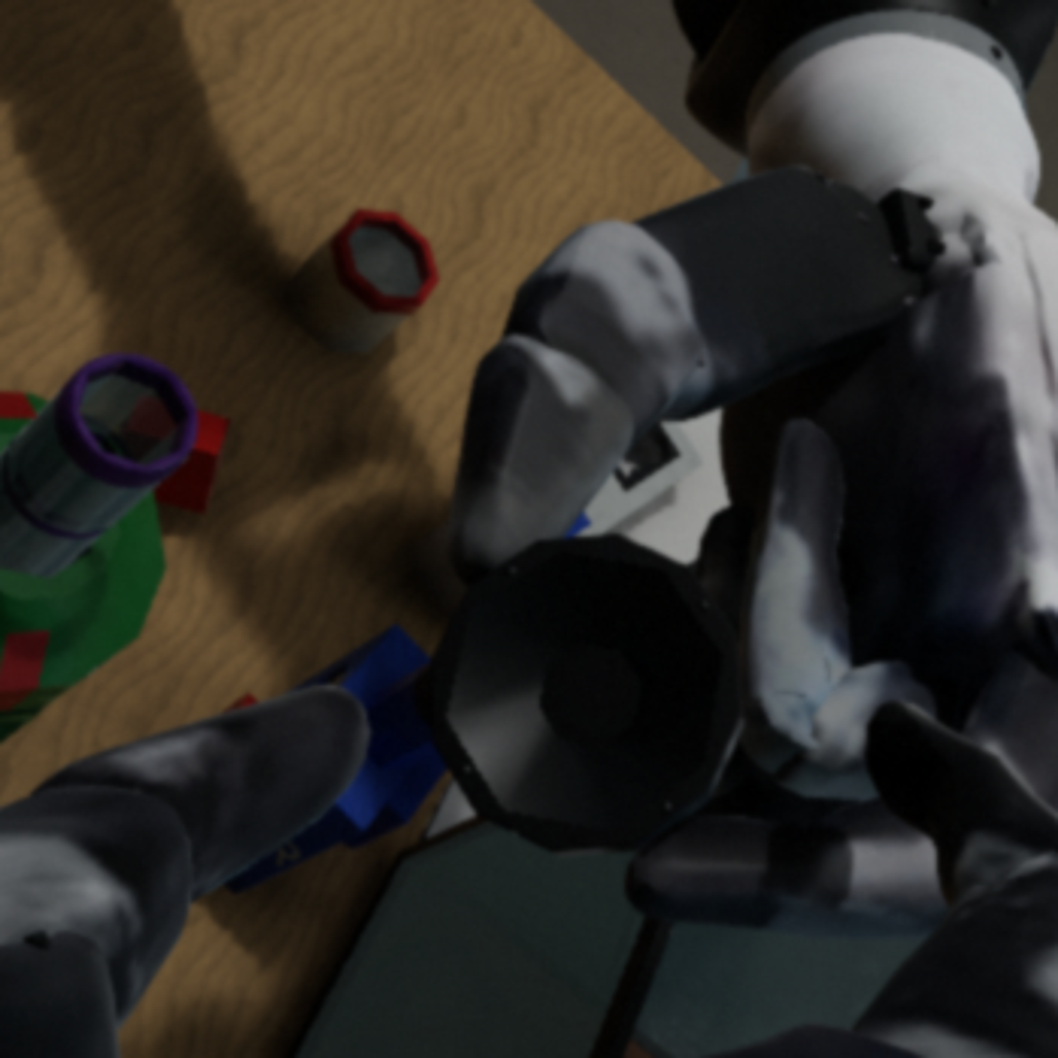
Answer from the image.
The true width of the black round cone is 34 millimeters.
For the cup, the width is 50 millimeters.
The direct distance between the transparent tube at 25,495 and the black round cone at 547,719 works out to 148 millimeters.
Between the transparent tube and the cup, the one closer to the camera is the transparent tube.
